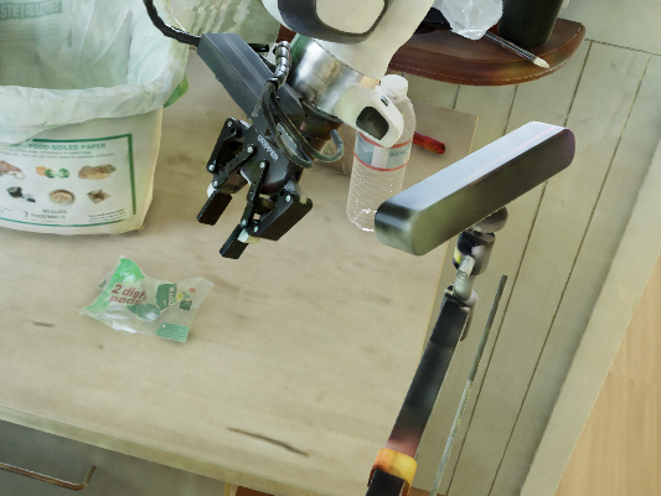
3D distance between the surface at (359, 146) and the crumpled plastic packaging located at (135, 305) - 29.6 cm
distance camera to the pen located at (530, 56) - 120.8 cm
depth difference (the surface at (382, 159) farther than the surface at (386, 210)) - 48.0 cm
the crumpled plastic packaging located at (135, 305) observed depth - 103.8 cm
